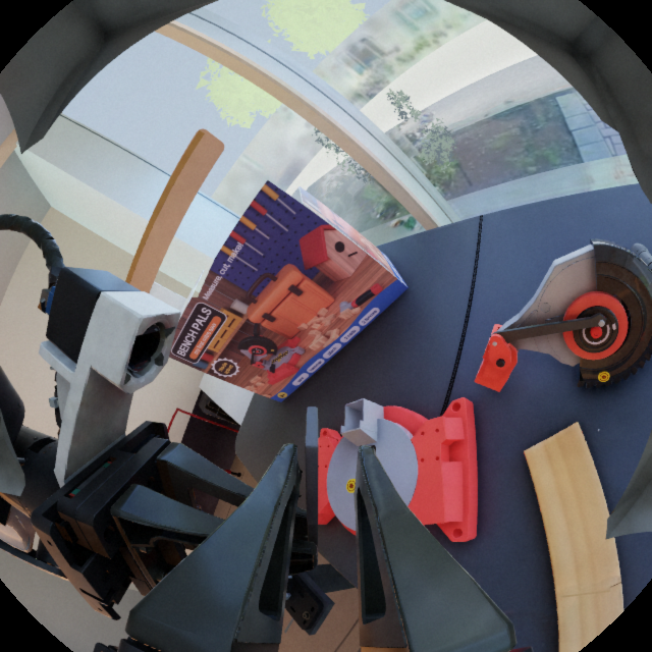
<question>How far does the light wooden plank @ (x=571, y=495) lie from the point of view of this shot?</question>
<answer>That's 0.152 m.</answer>
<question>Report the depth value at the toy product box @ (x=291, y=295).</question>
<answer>It's about 0.471 m away.</answer>
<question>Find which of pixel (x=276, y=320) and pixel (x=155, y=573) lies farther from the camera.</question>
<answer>Looks like pixel (x=276, y=320).</answer>
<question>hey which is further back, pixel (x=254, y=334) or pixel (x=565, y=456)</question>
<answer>That's pixel (x=254, y=334).</answer>
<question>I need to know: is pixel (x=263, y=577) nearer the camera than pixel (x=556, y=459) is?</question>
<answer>yep</answer>
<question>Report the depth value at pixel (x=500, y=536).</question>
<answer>Pixel (x=500, y=536) sits about 0.193 m away.</answer>
